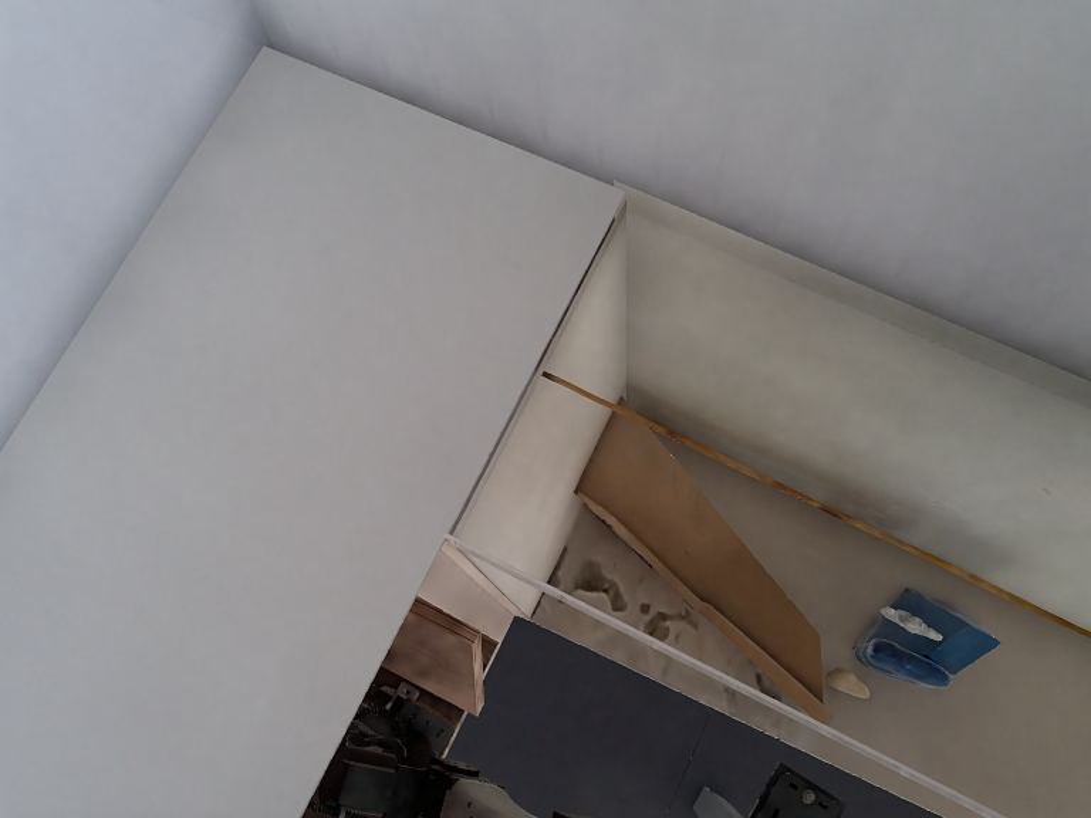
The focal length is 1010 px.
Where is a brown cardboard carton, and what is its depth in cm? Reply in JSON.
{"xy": [767, 624], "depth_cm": 105.4}
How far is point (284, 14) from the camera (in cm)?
74.6
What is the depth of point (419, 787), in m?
0.946
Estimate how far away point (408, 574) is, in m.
0.660
